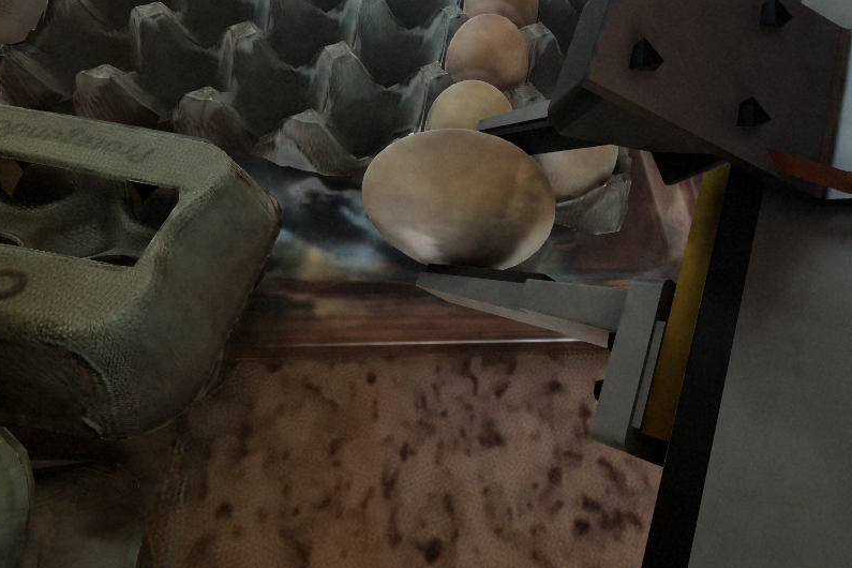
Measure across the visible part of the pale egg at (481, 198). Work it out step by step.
Real size ≈ 5.5 cm
Opposite edges: (362, 190), (555, 204)
Size in the image = sqrt((555 - 362)^2 + (204 - 190)^2) = 194 px
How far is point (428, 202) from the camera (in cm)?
14.8
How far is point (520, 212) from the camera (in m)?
0.15
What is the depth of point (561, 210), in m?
0.26
